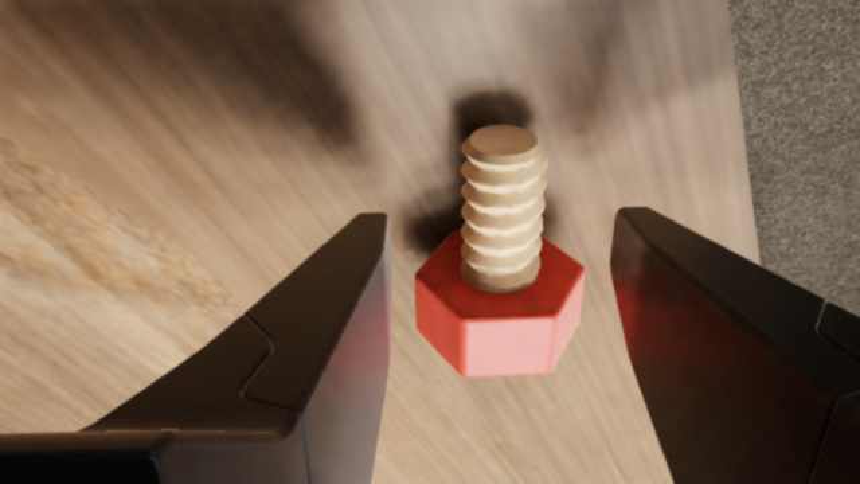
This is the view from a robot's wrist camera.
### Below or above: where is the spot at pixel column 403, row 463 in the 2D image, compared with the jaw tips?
below

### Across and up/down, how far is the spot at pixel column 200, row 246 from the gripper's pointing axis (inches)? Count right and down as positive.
[-1.9, 0.5]

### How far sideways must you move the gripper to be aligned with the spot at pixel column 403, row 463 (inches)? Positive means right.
-0.6

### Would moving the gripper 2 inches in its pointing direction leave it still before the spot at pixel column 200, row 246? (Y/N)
N

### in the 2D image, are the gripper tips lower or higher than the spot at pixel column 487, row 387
higher

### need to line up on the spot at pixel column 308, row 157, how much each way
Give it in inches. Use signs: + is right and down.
[-1.1, -0.3]

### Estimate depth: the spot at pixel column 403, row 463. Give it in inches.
7.9

